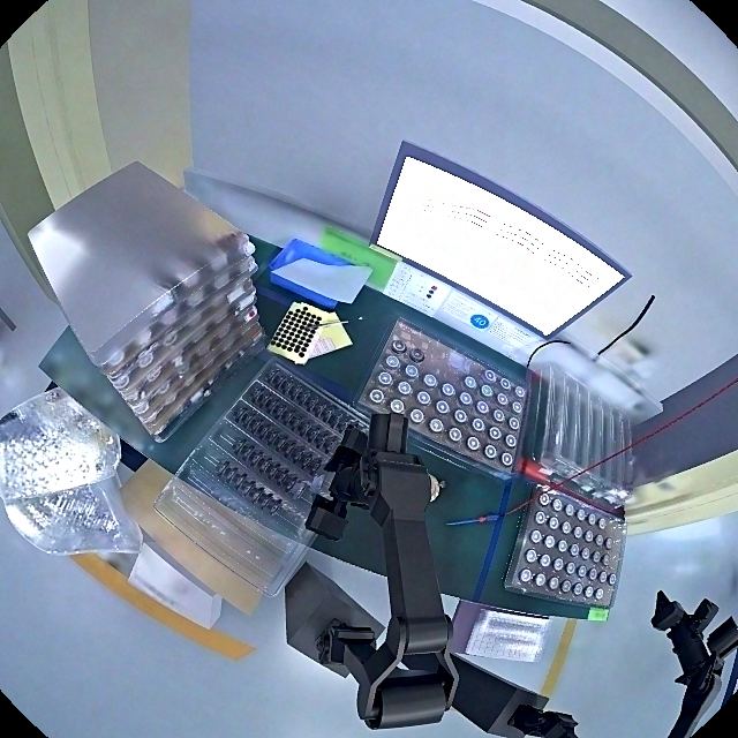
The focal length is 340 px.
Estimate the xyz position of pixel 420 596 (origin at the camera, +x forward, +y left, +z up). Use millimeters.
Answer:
(248, -45, -200)

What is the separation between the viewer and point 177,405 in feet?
1.954

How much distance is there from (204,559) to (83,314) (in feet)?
2.435

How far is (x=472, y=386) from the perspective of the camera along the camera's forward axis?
31.14 inches

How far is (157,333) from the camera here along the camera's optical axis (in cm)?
43.2

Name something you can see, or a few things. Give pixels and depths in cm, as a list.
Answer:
- black dot sticker sheet (298, 341): 78.1 cm
- blue test probe (487, 518): 67.7 cm
- clear tray (438, 351): 84.2 cm
- plastic tray (180, 295): 43.0 cm
- flat grey rectangular sheet (90, 255): 39.7 cm

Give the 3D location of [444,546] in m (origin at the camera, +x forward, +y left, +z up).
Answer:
(0.639, -0.161, -0.378)

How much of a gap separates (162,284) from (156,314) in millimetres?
44

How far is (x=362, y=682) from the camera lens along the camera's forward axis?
212 mm

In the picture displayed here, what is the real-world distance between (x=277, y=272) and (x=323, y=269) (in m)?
0.120

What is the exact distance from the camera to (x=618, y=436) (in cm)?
82.3

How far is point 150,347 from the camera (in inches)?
17.36

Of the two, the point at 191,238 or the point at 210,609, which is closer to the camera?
the point at 191,238

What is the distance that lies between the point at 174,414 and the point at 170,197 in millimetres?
422

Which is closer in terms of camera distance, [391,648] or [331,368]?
[391,648]

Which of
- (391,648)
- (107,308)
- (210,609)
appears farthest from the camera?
(210,609)

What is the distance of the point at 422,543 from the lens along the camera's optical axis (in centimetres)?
30.2

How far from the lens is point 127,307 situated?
0.378 metres
